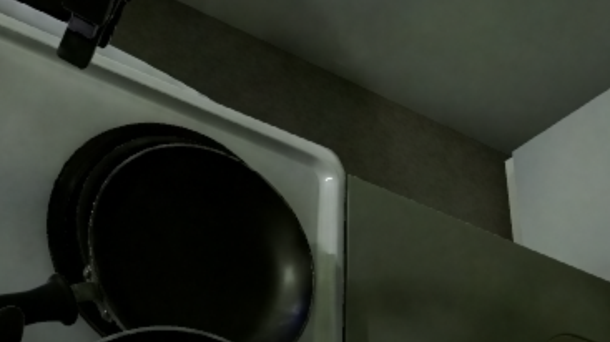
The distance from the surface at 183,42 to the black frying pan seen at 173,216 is 1.49 meters.
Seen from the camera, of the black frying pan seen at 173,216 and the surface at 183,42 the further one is the surface at 183,42.
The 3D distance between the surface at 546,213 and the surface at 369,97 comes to 0.62 meters.
